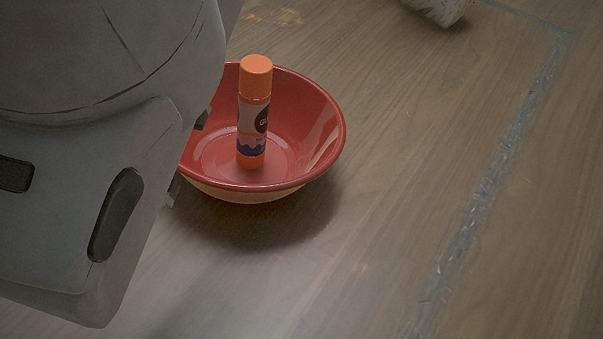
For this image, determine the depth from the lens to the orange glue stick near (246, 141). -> ~45.0 centimeters
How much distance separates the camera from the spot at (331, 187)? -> ~47.4 centimeters
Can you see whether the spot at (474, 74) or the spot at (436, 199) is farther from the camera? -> the spot at (474, 74)
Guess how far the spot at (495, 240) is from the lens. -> ~45.7 centimeters
